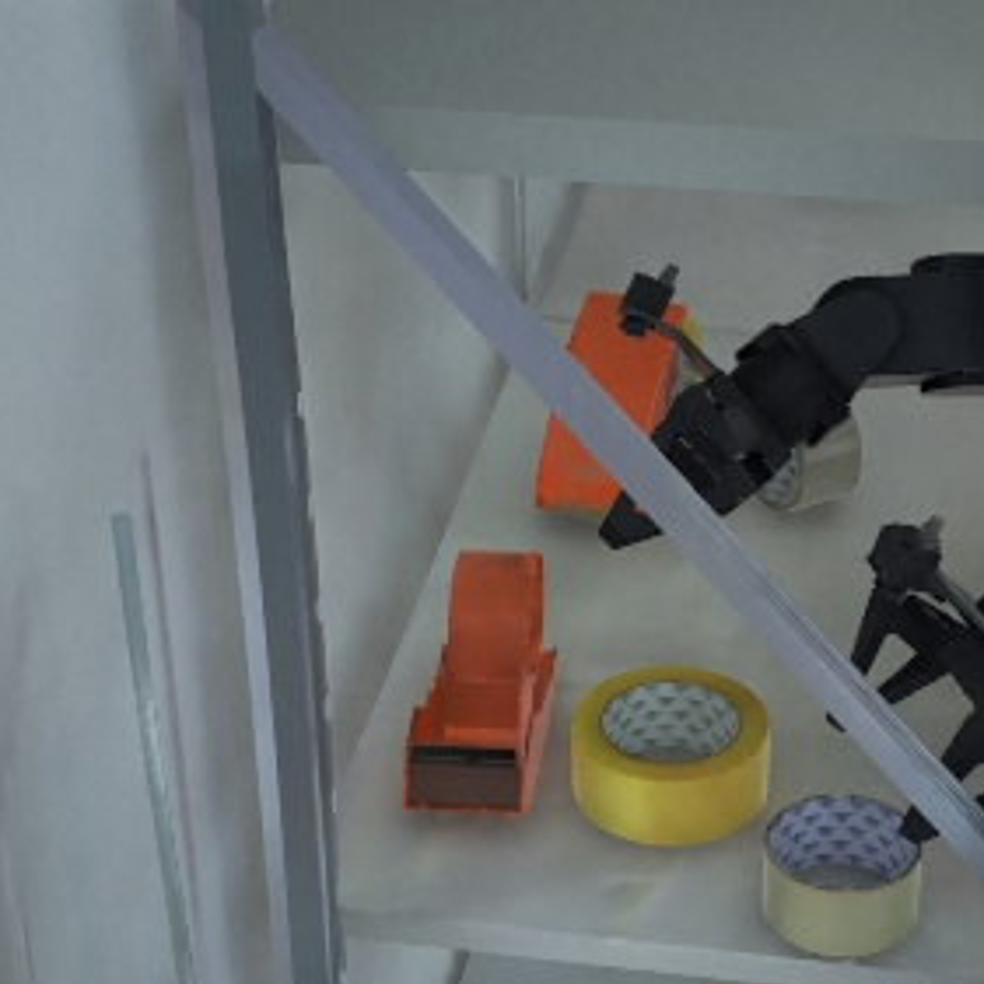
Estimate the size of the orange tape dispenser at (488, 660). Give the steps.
Physical span ≈ 14.7 cm
Edges: (464, 811), (507, 550)
Span in the image = √((507 - 464)² + (811 - 550)²) = 265 px
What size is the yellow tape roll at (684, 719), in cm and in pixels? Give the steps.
Physical span ≈ 11.1 cm
Edges: (570, 756), (770, 756)
Span in the image = 770 - 570 = 200 px
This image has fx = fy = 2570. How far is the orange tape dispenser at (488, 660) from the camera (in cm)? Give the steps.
Distance from the camera = focal length × physical span / span in the image = 2570 × 14.7 / 265 = 142.6 cm
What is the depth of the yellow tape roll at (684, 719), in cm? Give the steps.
Distance from the camera = focal length × physical span / span in the image = 2570 × 11.1 / 200 = 142.6 cm
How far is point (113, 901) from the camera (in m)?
1.18
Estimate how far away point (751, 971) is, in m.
1.35
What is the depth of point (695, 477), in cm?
151.9
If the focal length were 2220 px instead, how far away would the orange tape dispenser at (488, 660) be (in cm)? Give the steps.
Distance from the camera = focal length × physical span / span in the image = 2220 × 14.7 / 265 = 123.1 cm
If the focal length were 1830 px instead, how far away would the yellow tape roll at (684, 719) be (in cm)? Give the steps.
Distance from the camera = focal length × physical span / span in the image = 1830 × 11.1 / 200 = 101.6 cm
